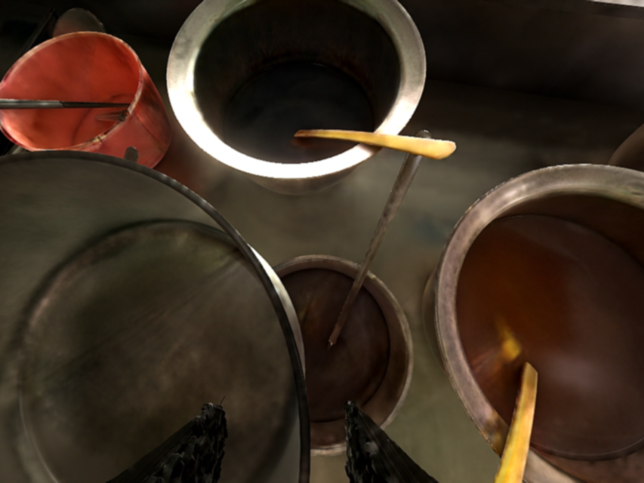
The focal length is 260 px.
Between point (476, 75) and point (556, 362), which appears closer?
point (556, 362)

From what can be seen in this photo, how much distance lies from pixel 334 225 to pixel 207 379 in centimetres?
26.2

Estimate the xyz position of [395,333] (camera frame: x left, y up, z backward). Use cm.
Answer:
(-7.5, -9.8, -28.4)

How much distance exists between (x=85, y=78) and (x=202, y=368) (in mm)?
484

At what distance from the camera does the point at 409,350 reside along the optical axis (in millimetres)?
251

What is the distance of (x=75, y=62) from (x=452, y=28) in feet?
1.753

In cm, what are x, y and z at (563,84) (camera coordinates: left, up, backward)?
(-36.0, 23.8, -42.8)

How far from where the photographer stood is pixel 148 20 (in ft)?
1.373

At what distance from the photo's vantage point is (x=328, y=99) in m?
0.366

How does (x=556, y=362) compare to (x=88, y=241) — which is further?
(x=556, y=362)

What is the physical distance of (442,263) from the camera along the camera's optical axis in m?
0.221

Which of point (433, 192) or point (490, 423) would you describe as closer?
point (490, 423)

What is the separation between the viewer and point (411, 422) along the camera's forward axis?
1.032 feet

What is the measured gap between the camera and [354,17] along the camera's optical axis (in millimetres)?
311

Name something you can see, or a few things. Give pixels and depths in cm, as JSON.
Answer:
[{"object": "ladle", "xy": [391, 210], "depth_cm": 26.1}, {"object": "chopstick", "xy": [60, 106], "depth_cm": 31.9}]

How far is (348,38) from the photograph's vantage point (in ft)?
1.103

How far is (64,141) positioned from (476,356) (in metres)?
0.607

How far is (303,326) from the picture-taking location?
0.305 metres
